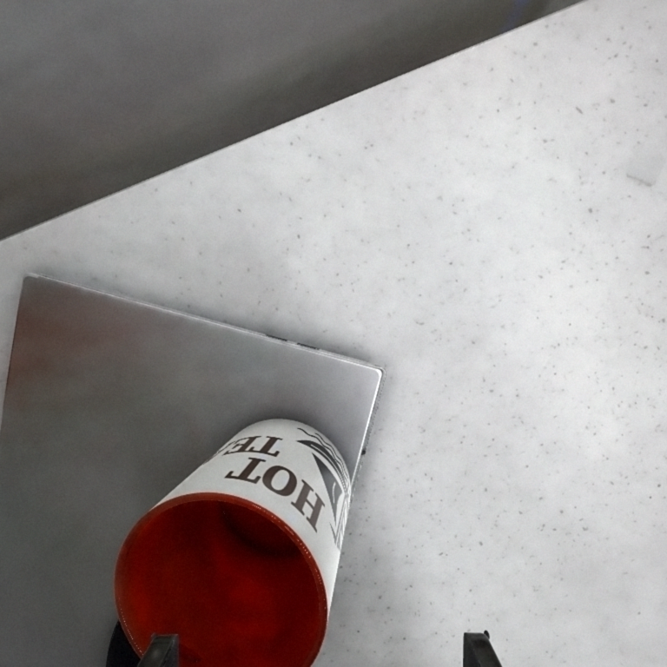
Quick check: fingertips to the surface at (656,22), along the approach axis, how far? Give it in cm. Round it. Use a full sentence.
The forward distance from the fingertips along the approach axis to the surface at (656,22) is 10 cm.

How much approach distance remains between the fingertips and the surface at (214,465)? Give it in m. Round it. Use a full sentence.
Looking down the gripper's axis, the fingertips are behind the surface at (214,465) by 0.05 m.

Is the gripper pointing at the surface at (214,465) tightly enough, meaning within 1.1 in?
no

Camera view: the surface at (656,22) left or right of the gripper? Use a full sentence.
The side of the gripper that the surface at (656,22) is on is the right.

